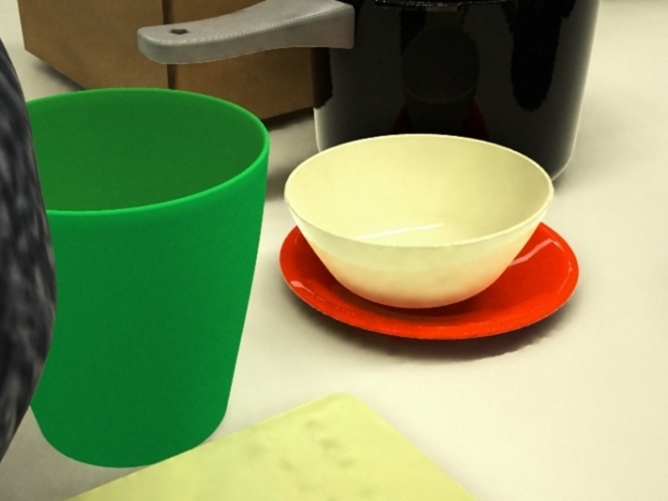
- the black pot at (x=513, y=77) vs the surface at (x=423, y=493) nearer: The surface at (x=423, y=493).
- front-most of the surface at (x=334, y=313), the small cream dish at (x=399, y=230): The surface at (x=334, y=313).
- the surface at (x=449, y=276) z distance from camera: 11.9 inches.
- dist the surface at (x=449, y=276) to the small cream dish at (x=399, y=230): 2.4 inches.
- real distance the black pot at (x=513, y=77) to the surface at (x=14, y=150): 8.7 inches.
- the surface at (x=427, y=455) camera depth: 10.7 inches.
